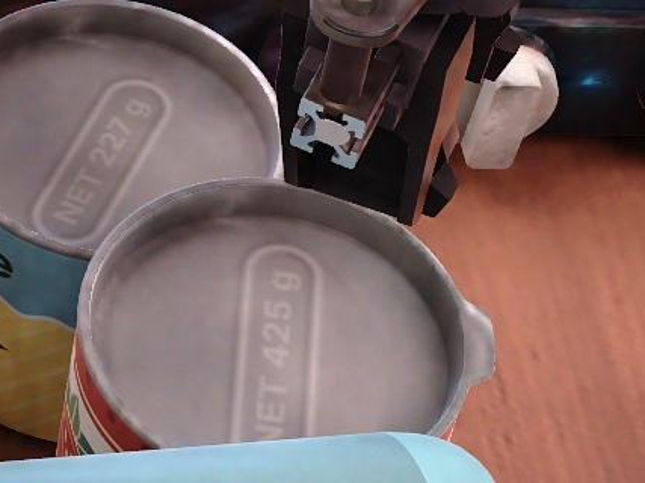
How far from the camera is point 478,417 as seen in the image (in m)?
0.577

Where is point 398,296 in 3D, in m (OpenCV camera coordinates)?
(0.013, 0.009, 0.495)

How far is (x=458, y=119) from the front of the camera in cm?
60.3

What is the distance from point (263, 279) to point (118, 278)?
0.97 inches

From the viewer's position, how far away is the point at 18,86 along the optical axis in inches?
21.54

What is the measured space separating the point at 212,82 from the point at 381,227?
73mm

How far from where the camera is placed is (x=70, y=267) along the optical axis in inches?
20.32

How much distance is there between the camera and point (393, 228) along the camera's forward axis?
495mm

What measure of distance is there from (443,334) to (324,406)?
2.7 cm

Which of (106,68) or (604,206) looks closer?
(106,68)

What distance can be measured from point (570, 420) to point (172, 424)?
13.3 centimetres

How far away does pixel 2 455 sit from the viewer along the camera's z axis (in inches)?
21.72

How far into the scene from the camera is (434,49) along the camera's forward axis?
17.04 inches

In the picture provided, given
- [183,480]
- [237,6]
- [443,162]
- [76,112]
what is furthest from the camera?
[237,6]

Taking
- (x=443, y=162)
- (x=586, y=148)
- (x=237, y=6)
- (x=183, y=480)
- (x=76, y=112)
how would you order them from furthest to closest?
1. (x=586, y=148)
2. (x=237, y=6)
3. (x=76, y=112)
4. (x=443, y=162)
5. (x=183, y=480)

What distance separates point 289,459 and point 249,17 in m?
0.227

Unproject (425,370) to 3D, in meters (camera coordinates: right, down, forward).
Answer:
(0.017, 0.022, 0.485)

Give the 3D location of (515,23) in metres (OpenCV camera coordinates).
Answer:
(0.040, -0.045, 0.598)

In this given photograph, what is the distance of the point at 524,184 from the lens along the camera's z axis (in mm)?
621

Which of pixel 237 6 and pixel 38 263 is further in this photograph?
pixel 237 6

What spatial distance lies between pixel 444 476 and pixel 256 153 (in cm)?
18.0

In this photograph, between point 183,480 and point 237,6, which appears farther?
point 237,6

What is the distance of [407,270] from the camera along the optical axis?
0.497 meters
